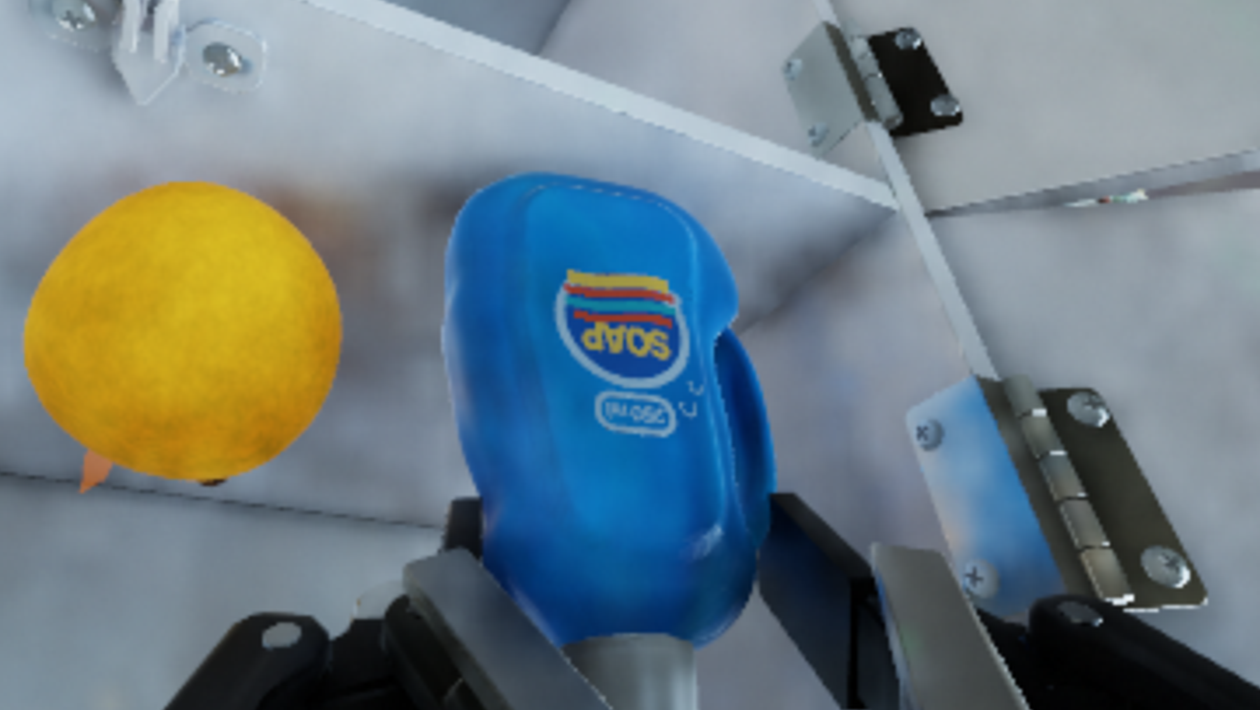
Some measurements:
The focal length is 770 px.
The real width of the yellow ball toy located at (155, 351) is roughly 6.1cm.
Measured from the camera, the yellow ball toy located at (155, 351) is 14.6cm away.
